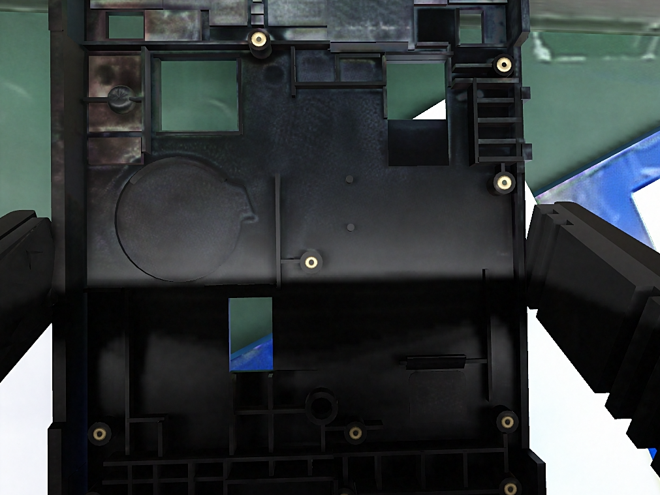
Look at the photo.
Measured from the camera, the point at x=213, y=337 is 7 cm away.
Measured from the camera, the point at x=305, y=139 is 7 cm away.
Measured from the camera, the point at x=333, y=494 is 7 cm away.
